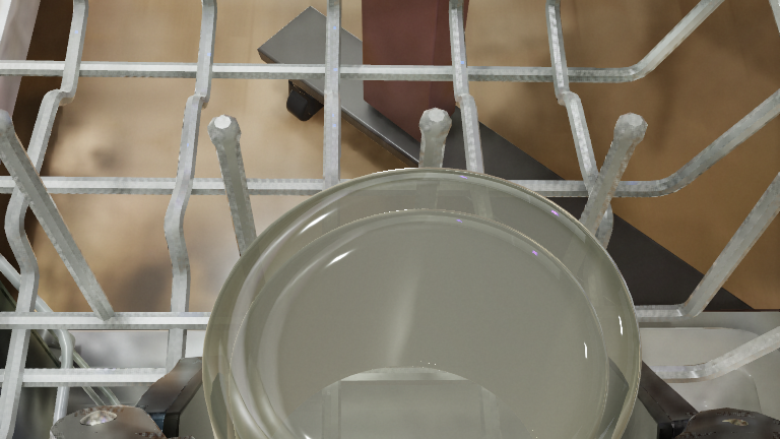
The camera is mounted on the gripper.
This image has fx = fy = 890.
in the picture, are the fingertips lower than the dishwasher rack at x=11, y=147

Yes.

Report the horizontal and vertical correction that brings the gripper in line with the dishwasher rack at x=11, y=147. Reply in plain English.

Adjust 7.5 centimetres left and 4.5 centimetres up.

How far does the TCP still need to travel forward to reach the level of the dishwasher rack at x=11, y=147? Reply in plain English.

About 1.1 centimetres, forward only.

